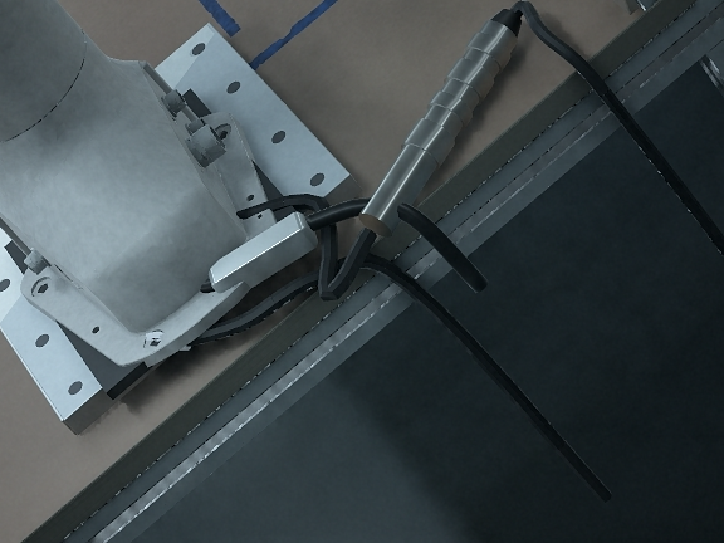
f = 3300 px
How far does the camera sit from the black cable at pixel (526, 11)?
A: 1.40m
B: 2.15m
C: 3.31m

B: 2.15m

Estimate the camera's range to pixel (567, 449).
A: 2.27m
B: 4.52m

A: 2.27m

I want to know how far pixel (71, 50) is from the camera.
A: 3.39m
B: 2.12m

B: 2.12m

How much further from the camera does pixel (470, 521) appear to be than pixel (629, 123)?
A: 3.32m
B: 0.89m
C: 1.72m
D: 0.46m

B: 0.89m

